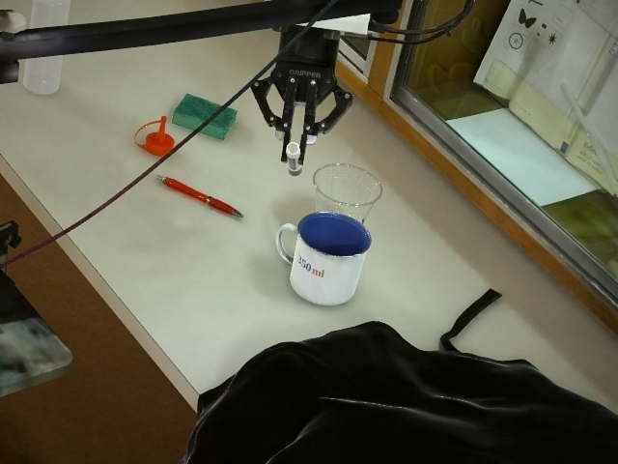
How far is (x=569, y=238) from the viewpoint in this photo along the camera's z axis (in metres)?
2.561

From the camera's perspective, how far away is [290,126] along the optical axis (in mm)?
2464

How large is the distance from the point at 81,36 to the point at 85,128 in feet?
3.111

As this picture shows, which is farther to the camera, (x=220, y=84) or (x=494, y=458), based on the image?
(x=220, y=84)

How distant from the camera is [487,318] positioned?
2.611m

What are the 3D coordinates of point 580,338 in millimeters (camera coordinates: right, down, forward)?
(363, 142, 2614)

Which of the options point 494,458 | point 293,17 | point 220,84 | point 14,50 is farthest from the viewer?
point 220,84

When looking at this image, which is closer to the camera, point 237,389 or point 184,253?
point 237,389

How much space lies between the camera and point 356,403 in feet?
7.620

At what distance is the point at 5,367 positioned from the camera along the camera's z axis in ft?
7.367

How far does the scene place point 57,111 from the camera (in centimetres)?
281.4

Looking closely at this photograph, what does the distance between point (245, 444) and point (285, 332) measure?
26.8 centimetres

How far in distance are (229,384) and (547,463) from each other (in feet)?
1.291

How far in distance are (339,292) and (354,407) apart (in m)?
0.269

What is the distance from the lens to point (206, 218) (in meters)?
2.672

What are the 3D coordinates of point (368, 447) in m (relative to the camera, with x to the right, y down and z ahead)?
(0.069, 0.251, 2.290)

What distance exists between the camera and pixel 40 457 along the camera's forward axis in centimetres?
334.6
